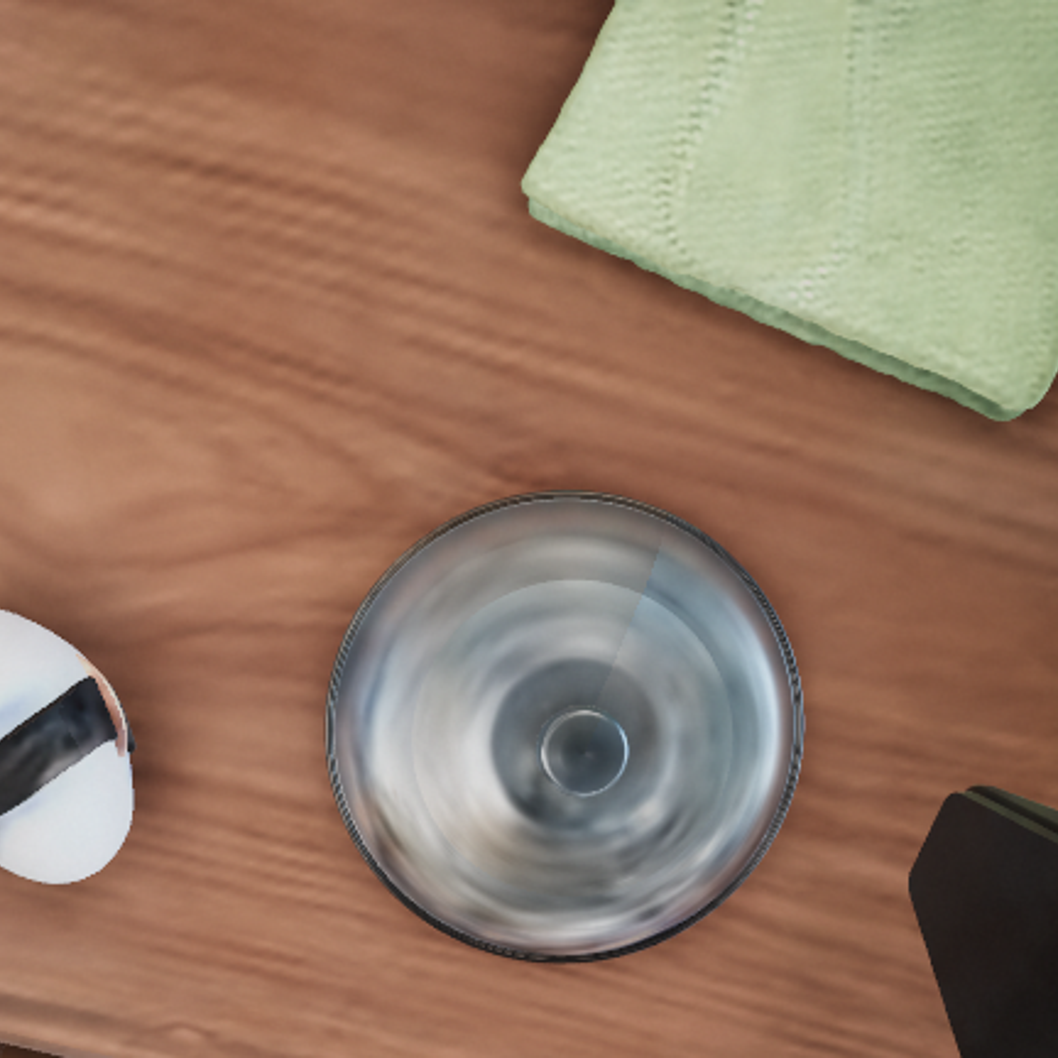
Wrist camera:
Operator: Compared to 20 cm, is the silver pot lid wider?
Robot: No.
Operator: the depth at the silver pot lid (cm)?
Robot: 28.8 cm.
